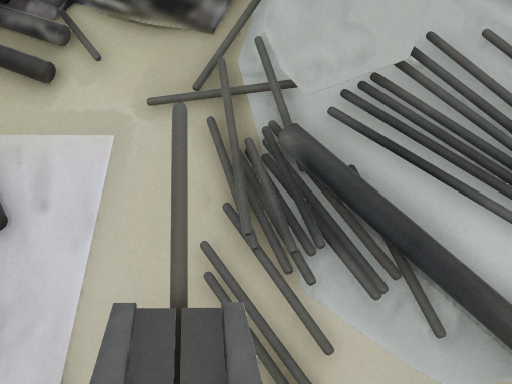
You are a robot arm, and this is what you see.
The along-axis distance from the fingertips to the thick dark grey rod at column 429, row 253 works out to 8.3 centimeters.
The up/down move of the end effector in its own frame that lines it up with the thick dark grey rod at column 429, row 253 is 2.9 centimeters down.
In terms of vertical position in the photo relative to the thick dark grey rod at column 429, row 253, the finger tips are further down.
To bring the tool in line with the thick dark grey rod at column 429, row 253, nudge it right.
